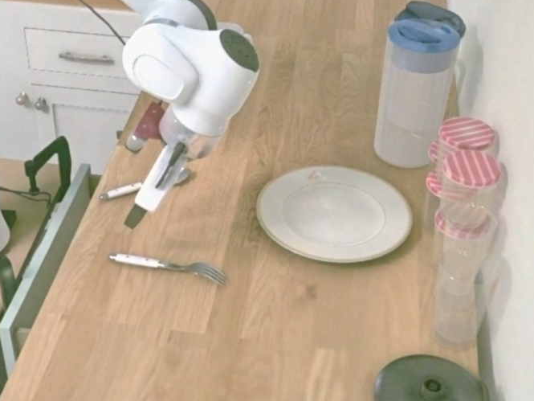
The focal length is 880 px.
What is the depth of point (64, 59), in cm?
226.6
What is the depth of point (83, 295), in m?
1.314
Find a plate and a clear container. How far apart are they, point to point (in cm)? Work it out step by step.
Plate: at (339, 225), depth ~ 144.6 cm
Clear container: at (478, 272), depth ~ 122.4 cm
Offset across the image ~ 17.5 cm
Depth offset = 144.6 - 122.4 = 22.2 cm
Distance = sqrt(offset across the image**2 + depth offset**2) = sqrt(17.5**2 + 22.2**2) = 28.3 cm
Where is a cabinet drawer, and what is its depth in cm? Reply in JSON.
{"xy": [67, 49], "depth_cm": 224.7}
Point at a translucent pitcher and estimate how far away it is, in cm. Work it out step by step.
Location: (413, 120)
Edge pixels: (379, 99), (455, 109)
Size in the image = sqrt((455 - 379)**2 + (109 - 99)**2) = 77 px
Physical size ~ 13.3 cm
Distance = focal length * physical size / size in the image = 880 * 13.3 / 77 = 152.0 cm
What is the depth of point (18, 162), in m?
1.824
